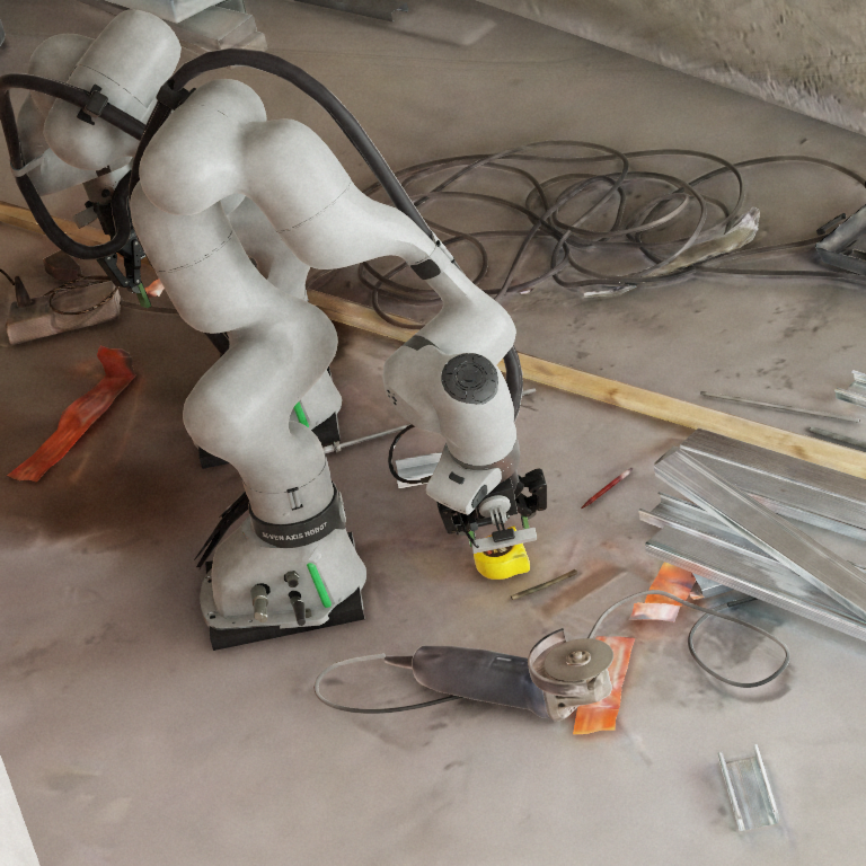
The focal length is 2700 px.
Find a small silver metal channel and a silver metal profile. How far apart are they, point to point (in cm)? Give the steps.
Small silver metal channel: at (742, 795), depth ≈ 315.2 cm
Silver metal profile: at (816, 573), depth ≈ 336.9 cm
Difference across the image ≈ 27.4 cm
Depth difference = 336.9 − 315.2 = 21.7 cm
Total distance = √(difference across the image² + depth difference²) = √(27.4² + 21.7²) = 35.0 cm
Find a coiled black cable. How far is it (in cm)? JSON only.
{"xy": [608, 279], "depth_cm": 409.3}
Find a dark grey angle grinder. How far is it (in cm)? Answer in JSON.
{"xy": [460, 673], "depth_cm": 334.3}
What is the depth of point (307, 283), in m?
4.213
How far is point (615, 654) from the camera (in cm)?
339.5
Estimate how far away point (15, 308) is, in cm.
427.6
